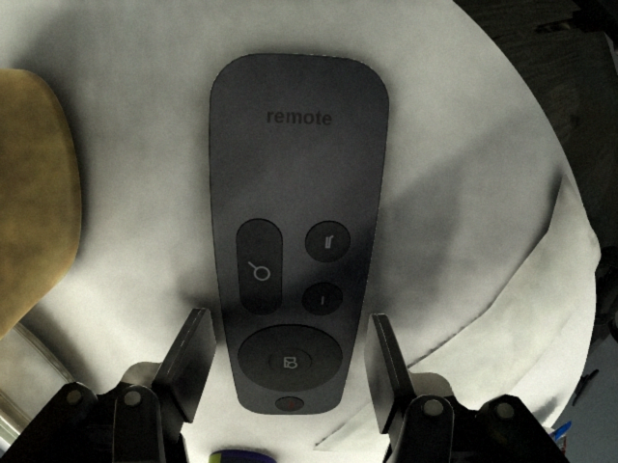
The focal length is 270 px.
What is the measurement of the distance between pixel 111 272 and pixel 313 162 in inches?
3.35

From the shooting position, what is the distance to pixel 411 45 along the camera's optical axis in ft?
0.211

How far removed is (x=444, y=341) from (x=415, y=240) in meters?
0.059

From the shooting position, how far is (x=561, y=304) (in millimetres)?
111

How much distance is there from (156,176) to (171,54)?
0.123ft

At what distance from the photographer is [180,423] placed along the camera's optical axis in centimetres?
6.1

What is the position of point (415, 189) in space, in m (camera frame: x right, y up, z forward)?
(0.034, 0.013, 0.081)

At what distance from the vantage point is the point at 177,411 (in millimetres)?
61

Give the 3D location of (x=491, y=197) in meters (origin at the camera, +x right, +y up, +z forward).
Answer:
(0.066, 0.013, 0.084)

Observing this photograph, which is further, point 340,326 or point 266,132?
point 340,326

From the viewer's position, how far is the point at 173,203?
0.077 metres

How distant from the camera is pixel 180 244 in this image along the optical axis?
8.3cm

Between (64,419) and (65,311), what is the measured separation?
0.079m

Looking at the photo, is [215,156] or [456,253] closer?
[215,156]

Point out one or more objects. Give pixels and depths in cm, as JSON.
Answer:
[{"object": "white cloth", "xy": [535, 322], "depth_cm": 11.3}, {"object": "dark grey remote", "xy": [275, 194], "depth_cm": 7.0}]

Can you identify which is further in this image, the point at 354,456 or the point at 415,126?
the point at 354,456

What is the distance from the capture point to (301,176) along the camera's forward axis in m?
0.069

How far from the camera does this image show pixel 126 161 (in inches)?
2.79
